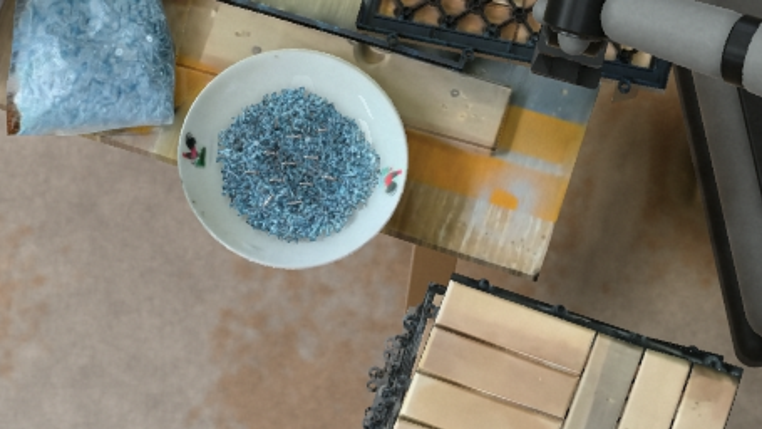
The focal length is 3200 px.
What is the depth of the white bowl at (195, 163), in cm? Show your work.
Physical size ≈ 22.4 cm
Edges: (191, 107), (394, 209)
Size in pixels = √((394 - 191)² + (209 - 107)²) = 227 px
Distance from the camera = focal length × physical size / size in pixels = 3200 × 22.4 / 227 = 315.8 cm
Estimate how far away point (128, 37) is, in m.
3.161
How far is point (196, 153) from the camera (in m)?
3.125
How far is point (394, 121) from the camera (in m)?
3.132
